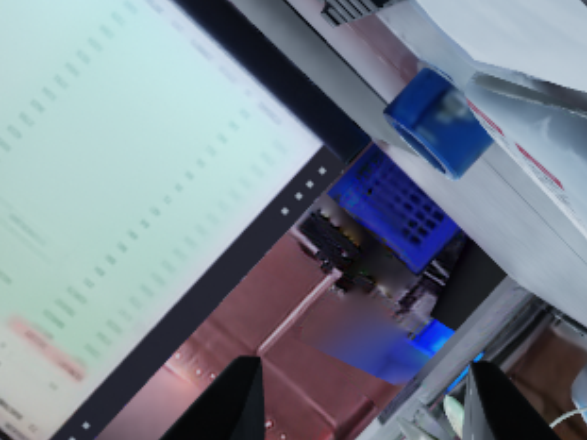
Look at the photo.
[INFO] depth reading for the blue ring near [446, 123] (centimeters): 68.8
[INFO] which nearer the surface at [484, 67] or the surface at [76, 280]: surface at [484, 67]
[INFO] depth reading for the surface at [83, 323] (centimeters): 69.0
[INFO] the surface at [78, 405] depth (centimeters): 69.7
